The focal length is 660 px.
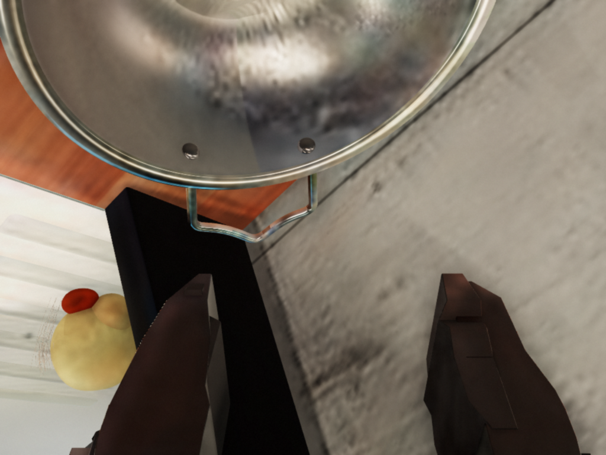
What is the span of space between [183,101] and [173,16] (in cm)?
1.9

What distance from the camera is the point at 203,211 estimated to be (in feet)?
0.68

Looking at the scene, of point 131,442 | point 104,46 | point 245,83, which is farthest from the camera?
point 245,83

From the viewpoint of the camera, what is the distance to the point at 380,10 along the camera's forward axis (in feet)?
0.51

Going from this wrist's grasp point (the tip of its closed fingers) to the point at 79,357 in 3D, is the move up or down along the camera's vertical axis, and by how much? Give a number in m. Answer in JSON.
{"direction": "down", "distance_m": 0.022}

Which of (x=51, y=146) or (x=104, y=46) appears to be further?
(x=51, y=146)

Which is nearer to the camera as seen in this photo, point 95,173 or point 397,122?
point 397,122

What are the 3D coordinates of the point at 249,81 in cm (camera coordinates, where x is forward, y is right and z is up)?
(16.3, -1.3, 3.6)

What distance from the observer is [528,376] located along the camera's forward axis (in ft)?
0.37

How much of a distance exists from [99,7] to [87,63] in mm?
12

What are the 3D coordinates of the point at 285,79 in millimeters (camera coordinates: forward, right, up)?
(164, -4, 37)

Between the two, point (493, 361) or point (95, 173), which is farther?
point (95, 173)

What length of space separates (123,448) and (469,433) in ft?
0.18

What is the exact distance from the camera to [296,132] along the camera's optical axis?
0.16 m

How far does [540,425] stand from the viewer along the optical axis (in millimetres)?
103

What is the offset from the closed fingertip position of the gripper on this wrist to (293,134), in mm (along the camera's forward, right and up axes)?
(22, -7, 42)

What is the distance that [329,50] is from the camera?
162 mm

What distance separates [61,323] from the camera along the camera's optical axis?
21.7 cm

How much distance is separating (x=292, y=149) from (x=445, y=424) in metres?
0.07

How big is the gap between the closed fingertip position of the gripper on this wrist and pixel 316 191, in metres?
0.04

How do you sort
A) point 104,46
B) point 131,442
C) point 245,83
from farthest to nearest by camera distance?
1. point 245,83
2. point 104,46
3. point 131,442

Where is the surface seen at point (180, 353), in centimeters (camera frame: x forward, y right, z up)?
(11.3, -2.1, -2.2)

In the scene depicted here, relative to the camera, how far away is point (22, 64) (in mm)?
116

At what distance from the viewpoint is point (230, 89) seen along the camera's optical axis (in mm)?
162

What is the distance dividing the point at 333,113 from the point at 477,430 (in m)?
0.09

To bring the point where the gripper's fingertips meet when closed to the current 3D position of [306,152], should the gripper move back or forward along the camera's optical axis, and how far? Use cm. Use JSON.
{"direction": "forward", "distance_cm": 2.0}

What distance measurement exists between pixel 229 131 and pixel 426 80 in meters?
0.05
